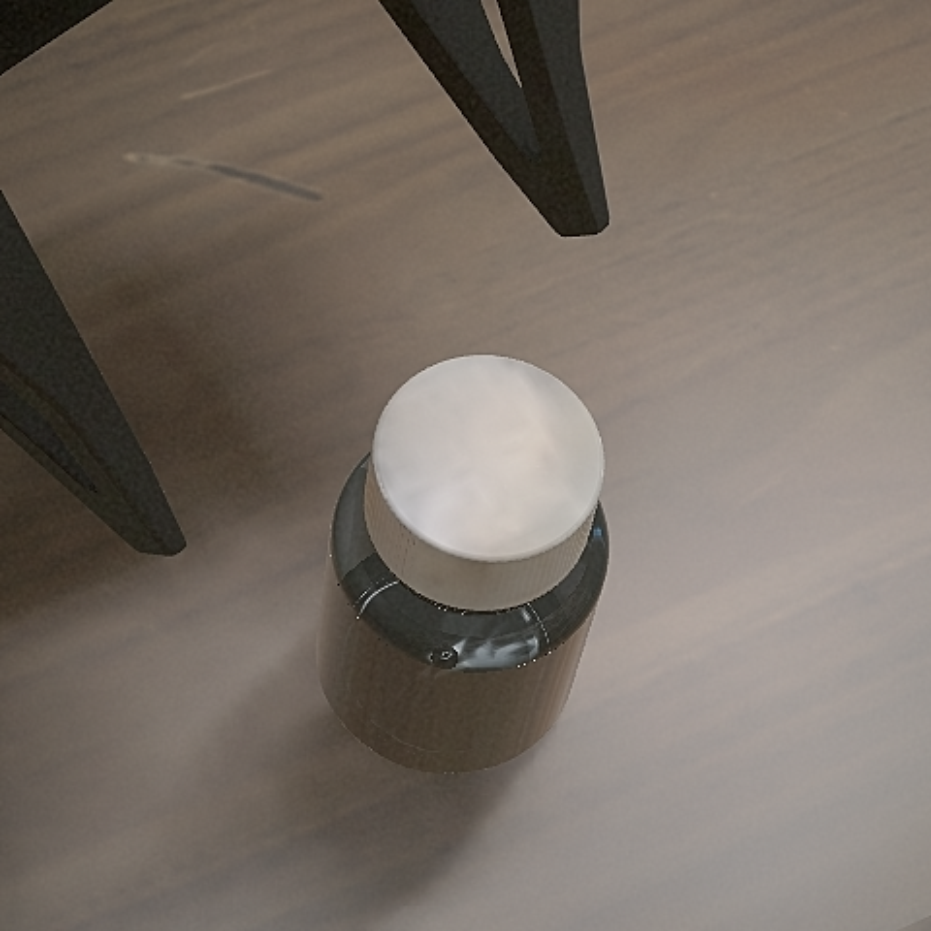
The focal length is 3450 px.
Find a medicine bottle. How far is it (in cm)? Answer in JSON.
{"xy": [416, 658], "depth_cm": 56.4}
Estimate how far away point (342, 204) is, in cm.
65.9
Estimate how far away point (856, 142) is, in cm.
68.2
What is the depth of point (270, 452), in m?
0.63
